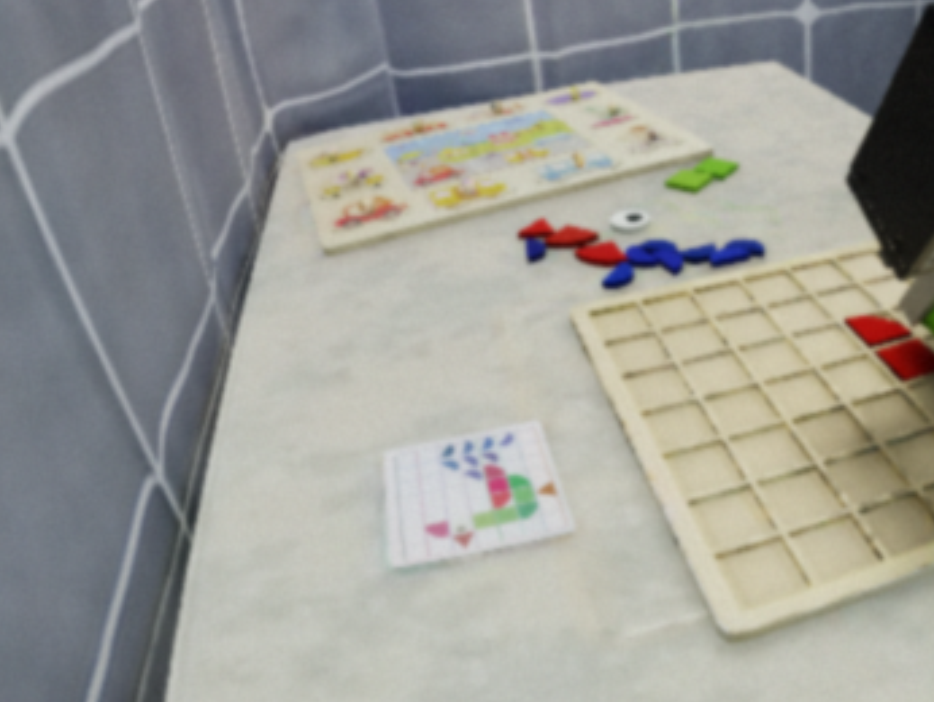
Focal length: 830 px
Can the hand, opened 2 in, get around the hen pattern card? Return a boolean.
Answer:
False
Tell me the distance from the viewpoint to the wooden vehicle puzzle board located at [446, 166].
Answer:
25.1 in
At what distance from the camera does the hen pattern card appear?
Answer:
12.5 in
